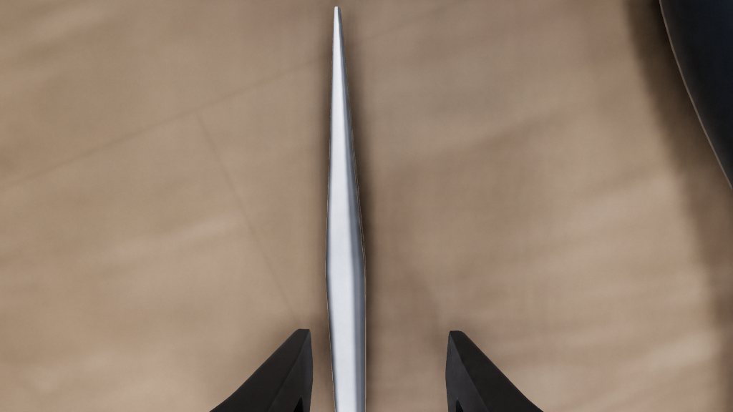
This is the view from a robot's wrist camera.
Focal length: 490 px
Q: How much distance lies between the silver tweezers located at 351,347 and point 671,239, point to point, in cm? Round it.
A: 8 centimeters
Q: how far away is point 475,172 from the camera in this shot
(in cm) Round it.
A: Its depth is about 11 centimeters.
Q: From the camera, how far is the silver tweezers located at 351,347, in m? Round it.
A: About 0.12 meters.
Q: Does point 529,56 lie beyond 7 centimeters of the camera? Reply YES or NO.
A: YES
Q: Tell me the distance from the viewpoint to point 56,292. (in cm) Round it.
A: Looks like 12 centimeters.
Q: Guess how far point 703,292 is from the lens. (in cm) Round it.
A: 12 centimeters from the camera.
